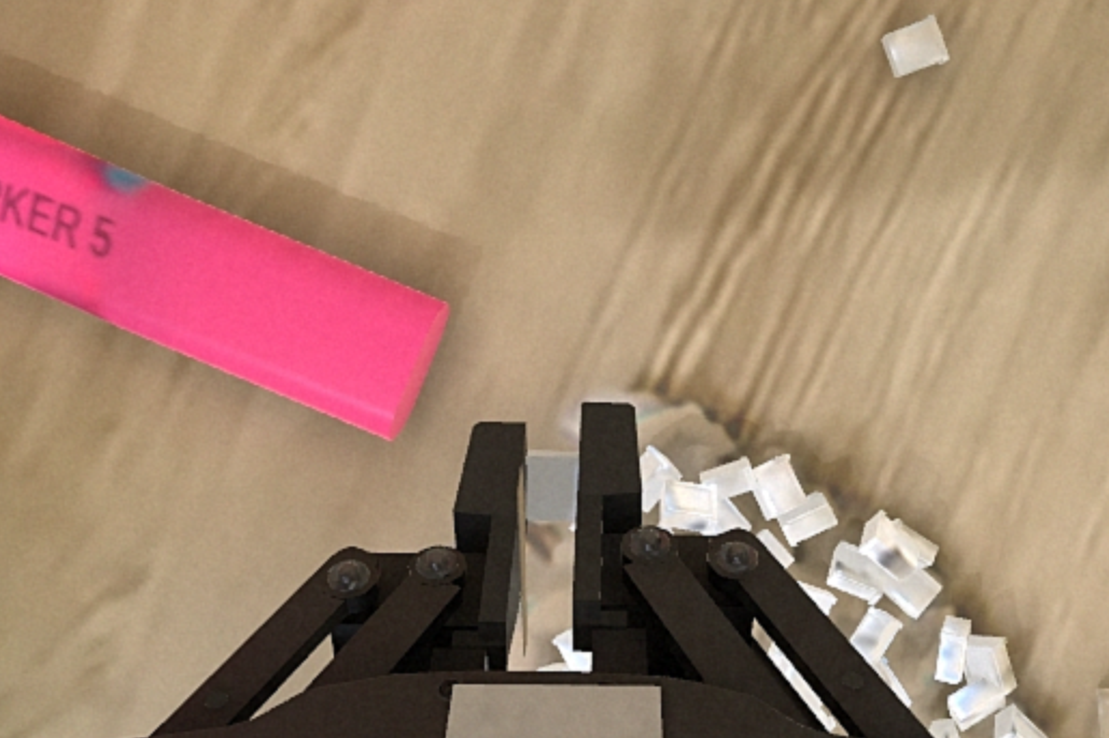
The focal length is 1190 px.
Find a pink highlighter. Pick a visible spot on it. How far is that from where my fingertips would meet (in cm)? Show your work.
Where the fingertips would meet: at (555, 443), depth: about 16.9 cm
Pink highlighter: at (313, 317), depth: about 20.4 cm
Ahead = object depth - fingertip depth = 20.4 - 16.9 = 3.5 cm
Right of the fingertips: about -4.3 cm
Down from the fingertips: about -1.8 cm
Distance = sqrt(ahead^2 + right^2 + down^2) = sqrt(3.5^2 + (-4.3)^2 + (-1.8)^2) = 5.8 cm
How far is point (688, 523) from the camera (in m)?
0.201
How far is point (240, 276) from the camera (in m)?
0.204
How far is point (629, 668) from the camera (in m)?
0.127
